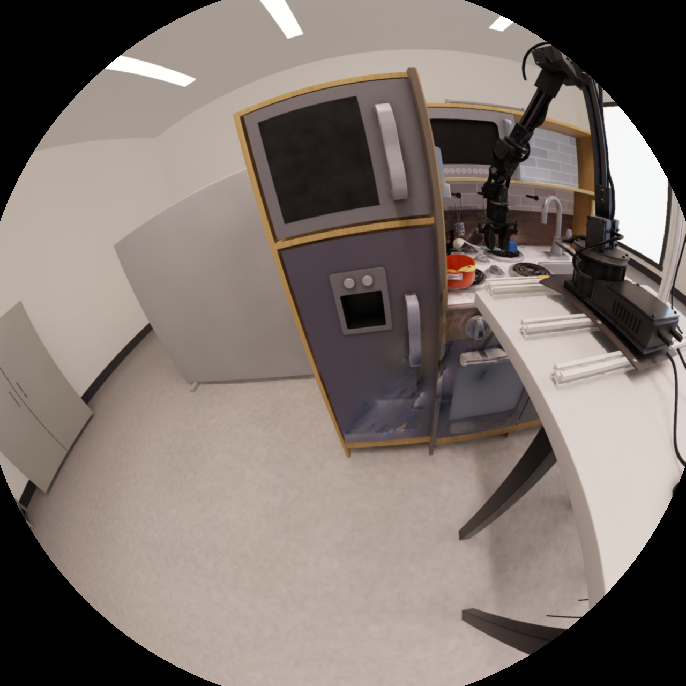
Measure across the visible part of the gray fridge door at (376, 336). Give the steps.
Real size: about 28.5 cm
Opposite edges: (310, 344), (437, 330)
Size in pixels = sqrt((437 - 310)^2 + (344 - 330)^2) = 128 px
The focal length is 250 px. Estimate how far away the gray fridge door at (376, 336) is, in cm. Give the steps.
Depth = focal length * real size / size in pixels = 250 * 28.5 / 128 = 55.7 cm
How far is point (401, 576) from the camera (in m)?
0.489
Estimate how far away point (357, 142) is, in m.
0.317
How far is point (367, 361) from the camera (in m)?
0.589
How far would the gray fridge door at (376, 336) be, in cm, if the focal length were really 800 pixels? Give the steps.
Depth = focal length * real size / size in pixels = 800 * 28.5 / 128 = 178.1 cm
